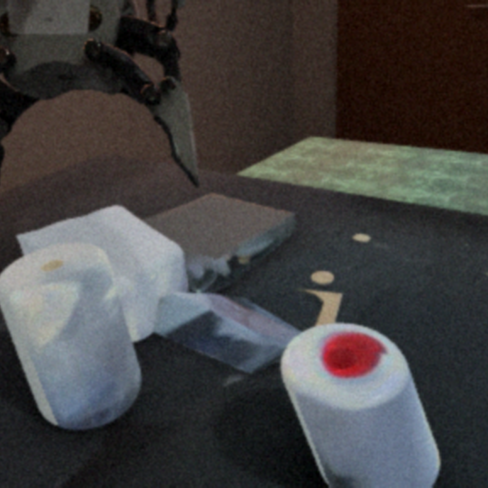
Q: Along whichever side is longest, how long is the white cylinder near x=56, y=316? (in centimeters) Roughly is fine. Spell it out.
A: ten centimetres
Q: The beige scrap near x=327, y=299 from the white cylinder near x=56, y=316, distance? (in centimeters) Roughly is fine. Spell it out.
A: nineteen centimetres
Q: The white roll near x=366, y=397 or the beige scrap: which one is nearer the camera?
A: the white roll
